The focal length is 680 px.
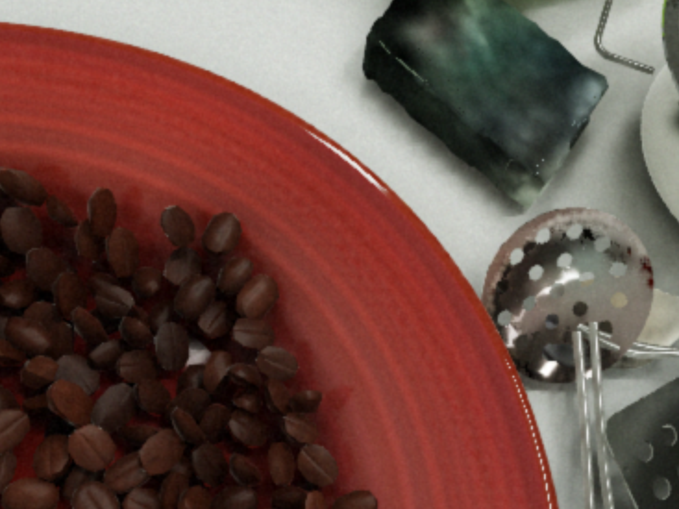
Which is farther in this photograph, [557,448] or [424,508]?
[557,448]

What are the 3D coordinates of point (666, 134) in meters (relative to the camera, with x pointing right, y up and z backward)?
(0.095, 0.035, -0.190)

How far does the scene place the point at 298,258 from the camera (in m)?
0.167

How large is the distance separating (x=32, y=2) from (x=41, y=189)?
7.5cm

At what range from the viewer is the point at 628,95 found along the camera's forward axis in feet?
0.716

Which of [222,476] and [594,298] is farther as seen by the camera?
[594,298]

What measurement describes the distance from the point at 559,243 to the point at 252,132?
82 mm

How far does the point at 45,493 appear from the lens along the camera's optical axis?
0.147m

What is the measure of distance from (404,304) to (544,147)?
6.5cm

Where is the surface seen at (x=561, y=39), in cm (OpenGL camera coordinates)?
(7.4, 7.1, -22.6)

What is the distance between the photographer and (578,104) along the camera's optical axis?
0.638 ft

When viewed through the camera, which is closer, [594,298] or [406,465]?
[406,465]

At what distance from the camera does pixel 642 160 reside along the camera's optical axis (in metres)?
0.208

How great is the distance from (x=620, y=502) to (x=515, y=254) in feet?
0.236

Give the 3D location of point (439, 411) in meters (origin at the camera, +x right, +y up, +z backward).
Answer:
(0.023, -0.036, -0.150)

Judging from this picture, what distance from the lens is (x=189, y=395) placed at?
15.8cm

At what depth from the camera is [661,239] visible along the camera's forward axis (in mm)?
196

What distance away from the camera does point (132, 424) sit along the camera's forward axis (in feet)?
0.528

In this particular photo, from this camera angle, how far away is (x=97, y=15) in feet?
0.701

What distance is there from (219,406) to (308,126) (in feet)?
0.234

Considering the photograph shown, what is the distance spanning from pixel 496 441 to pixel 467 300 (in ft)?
0.108
